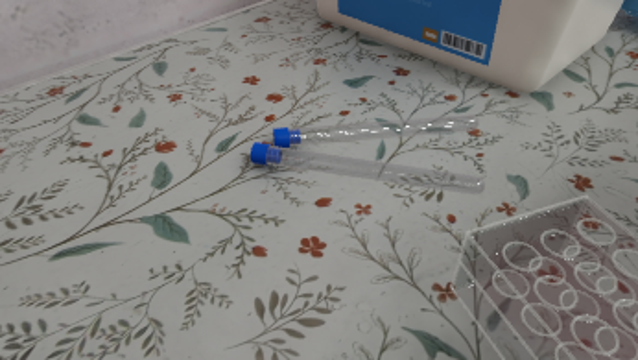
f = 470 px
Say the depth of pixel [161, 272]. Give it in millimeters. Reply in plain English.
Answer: Pixel [161, 272] is at a depth of 267 millimeters.
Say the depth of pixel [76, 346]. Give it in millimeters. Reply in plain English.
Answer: Pixel [76, 346] is at a depth of 232 millimeters.
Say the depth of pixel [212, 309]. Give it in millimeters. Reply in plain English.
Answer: Pixel [212, 309] is at a depth of 248 millimeters.
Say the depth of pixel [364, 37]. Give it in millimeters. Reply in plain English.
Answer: Pixel [364, 37] is at a depth of 511 millimeters.
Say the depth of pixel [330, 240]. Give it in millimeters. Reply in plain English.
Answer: Pixel [330, 240] is at a depth of 285 millimeters.
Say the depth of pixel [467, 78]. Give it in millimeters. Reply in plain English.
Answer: Pixel [467, 78] is at a depth of 441 millimeters.
